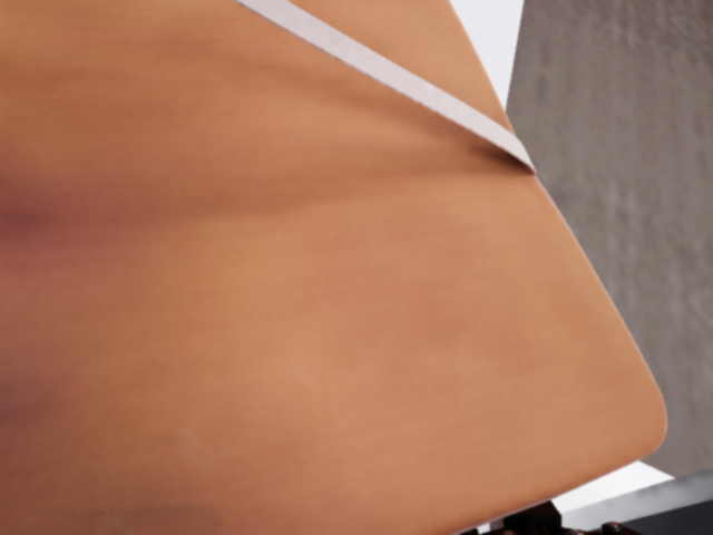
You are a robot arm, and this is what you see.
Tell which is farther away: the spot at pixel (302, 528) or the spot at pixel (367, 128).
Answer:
spot at pixel (367, 128)
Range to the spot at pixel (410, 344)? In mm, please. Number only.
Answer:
156
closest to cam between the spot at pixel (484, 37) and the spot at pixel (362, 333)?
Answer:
spot at pixel (362, 333)
